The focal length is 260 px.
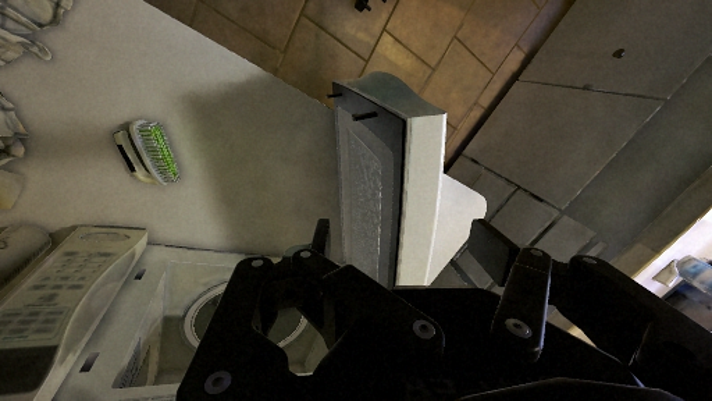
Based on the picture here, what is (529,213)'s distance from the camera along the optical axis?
1.04 m

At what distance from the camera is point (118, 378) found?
0.34 meters

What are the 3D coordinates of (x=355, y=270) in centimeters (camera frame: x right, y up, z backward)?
(0.0, -2.5, -9.1)

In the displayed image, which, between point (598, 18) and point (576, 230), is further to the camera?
point (598, 18)

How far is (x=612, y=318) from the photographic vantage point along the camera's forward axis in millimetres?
93

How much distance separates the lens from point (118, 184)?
1.453 ft

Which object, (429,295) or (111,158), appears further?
(111,158)

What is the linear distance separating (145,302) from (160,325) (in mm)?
171

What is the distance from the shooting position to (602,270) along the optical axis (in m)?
0.10

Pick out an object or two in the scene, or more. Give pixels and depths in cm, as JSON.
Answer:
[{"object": "brush", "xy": [167, 170], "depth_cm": 42.0}, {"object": "bottle", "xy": [704, 273], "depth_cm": 70.3}]

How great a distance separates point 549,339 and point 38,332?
48.3 cm

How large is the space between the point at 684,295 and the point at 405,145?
1278mm

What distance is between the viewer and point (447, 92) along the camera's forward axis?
4.343 feet

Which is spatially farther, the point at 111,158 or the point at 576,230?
the point at 576,230

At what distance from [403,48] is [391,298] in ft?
4.31

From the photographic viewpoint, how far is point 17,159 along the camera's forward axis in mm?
389

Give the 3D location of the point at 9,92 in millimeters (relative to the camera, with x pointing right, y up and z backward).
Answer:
(-469, 146, -352)

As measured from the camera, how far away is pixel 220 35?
96.9 centimetres
